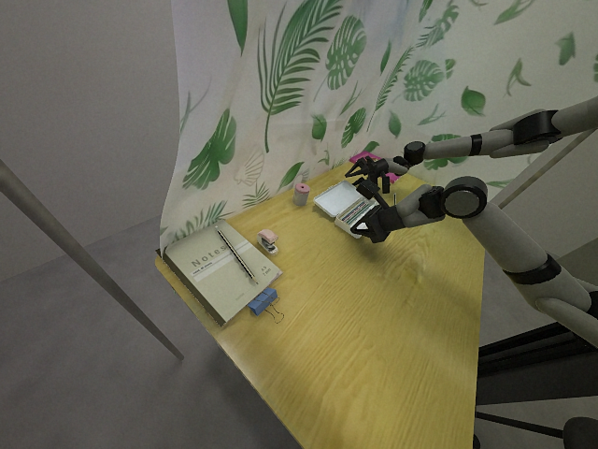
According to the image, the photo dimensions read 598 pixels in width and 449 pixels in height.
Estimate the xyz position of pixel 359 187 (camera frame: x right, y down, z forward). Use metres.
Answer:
(0.141, -0.086, 0.447)

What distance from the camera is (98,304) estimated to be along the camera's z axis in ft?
3.108

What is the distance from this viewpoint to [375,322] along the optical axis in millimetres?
383

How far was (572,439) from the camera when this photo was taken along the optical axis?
541mm

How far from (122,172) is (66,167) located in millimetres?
212

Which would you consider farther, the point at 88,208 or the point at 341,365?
the point at 88,208

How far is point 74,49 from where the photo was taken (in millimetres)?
760

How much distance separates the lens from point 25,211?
0.253 m

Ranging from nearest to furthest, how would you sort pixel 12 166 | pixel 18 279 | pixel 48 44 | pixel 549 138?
pixel 549 138 < pixel 48 44 < pixel 12 166 < pixel 18 279

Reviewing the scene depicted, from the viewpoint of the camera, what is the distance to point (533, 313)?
4.656 feet

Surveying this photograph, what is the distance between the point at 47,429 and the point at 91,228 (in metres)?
0.897

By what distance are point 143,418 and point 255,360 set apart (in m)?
0.835

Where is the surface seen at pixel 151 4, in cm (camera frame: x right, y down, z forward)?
(-66.1, -98.8, 85.9)

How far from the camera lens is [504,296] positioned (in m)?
1.482

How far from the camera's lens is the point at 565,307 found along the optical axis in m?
0.293

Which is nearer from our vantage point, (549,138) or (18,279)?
(549,138)

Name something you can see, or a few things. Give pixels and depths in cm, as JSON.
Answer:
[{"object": "blue binder clip", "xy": [257, 307], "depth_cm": 34.0}, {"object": "pale grey-green notebook", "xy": [202, 263], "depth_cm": 39.7}, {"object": "pink mini stapler", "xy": [265, 236], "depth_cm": 42.9}]

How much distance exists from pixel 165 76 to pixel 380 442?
157.4 centimetres
